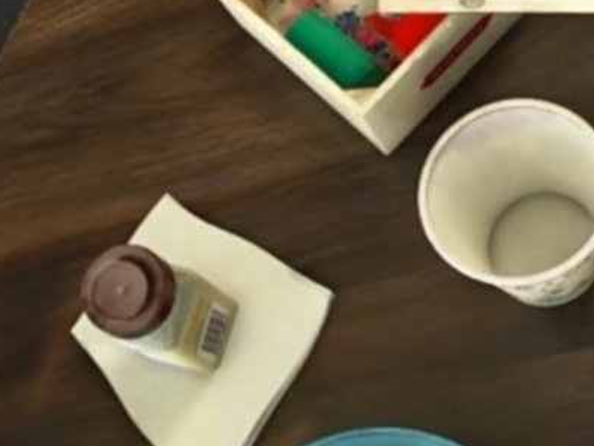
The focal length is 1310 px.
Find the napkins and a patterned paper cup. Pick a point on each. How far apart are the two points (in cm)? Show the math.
Napkins: pixel (269, 337), depth ≈ 70.9 cm
Patterned paper cup: pixel (494, 182), depth ≈ 67.5 cm
Offset in the image plane ≈ 14.7 cm
Depth offset = 70.9 - 67.5 = 3.4 cm
Total distance = √(offset in the image plane² + depth offset²) = √(14.7² + 3.4²) = 15.1 cm
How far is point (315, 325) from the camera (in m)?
0.708
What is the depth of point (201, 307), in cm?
67.0
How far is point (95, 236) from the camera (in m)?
0.769
